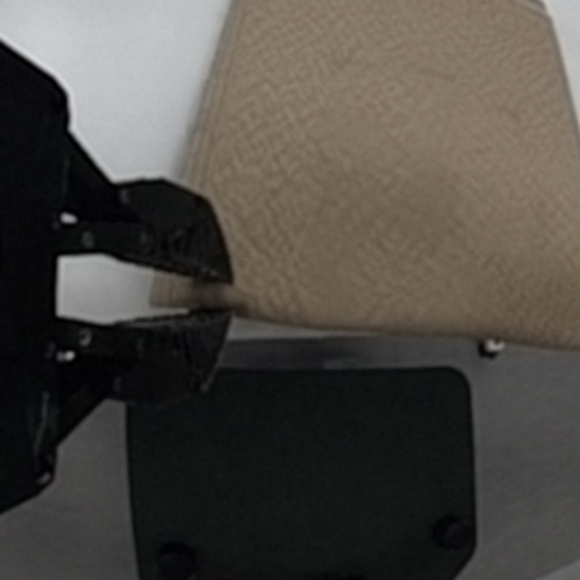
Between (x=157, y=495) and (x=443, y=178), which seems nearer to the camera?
(x=443, y=178)

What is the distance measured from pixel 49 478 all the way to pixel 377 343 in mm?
1054

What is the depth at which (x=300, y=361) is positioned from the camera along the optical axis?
105.0 centimetres

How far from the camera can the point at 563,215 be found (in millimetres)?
301

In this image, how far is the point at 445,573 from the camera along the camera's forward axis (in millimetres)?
677

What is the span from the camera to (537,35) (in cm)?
35.2

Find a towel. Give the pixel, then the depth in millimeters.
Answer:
(354, 110), 280 millimeters

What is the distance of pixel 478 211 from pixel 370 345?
2.799ft

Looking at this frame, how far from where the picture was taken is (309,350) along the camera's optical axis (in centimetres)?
105.9

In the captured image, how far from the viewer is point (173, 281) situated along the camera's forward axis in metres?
0.20

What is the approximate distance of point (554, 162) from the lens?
0.32 meters

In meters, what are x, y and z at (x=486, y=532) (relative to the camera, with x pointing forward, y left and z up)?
(1.021, -0.508, -0.686)

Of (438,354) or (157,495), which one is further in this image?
(438,354)

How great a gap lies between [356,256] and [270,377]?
1.617 ft

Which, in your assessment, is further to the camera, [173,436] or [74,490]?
[74,490]

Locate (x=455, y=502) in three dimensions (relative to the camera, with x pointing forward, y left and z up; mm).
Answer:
(710, -284, -395)

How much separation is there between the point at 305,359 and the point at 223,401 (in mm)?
395

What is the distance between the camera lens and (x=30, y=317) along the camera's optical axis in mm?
72
